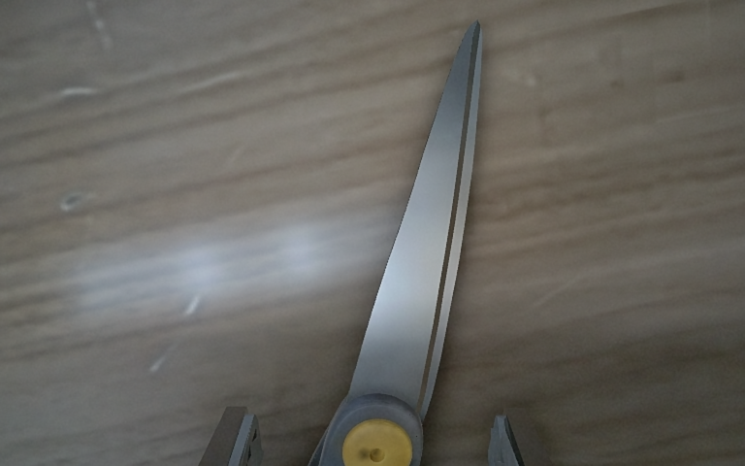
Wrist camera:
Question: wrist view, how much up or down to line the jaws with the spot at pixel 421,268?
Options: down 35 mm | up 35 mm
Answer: up 35 mm

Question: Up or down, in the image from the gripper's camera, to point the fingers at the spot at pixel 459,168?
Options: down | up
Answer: up

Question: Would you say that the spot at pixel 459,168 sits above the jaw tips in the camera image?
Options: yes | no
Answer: yes

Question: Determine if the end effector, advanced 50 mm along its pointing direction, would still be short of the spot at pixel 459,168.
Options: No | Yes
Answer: No

